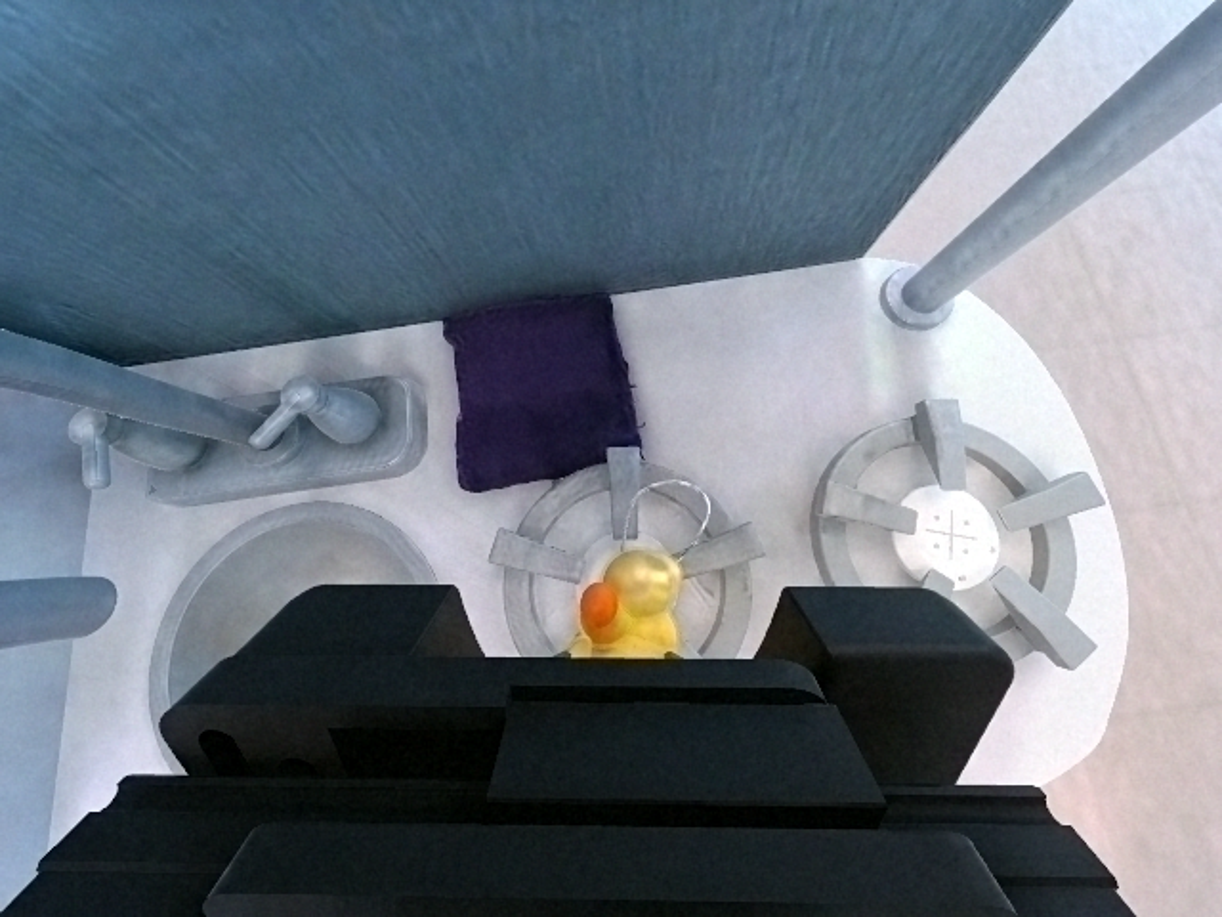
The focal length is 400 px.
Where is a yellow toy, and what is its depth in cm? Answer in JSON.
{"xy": [602, 618], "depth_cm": 13.3}
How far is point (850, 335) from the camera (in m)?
0.25
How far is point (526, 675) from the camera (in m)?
0.04
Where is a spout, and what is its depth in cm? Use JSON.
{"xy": [96, 390], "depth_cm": 14.4}
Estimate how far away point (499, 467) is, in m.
0.23
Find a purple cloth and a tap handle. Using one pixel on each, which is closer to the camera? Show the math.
Purple cloth: pixel (535, 352), depth ≈ 24.1 cm
Tap handle: pixel (338, 407), depth ≈ 20.1 cm
Depths: 20.1 < 24.1
Closer: tap handle
